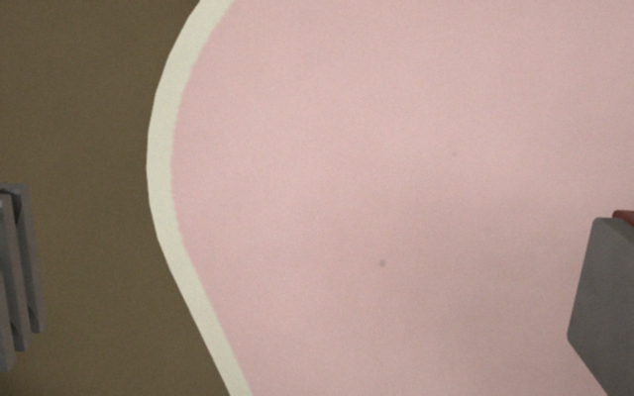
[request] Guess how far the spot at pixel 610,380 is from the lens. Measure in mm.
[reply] Roughly 64mm.
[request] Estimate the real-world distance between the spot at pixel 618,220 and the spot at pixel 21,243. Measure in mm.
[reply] I get 73mm.
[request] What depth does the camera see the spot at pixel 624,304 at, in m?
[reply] The camera is 0.062m from the spot at pixel 624,304.
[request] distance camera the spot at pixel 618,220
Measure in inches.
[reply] 2.7in from the camera.
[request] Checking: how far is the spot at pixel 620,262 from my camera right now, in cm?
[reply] Looks like 6.3cm.
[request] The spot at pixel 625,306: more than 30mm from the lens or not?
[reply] Yes.
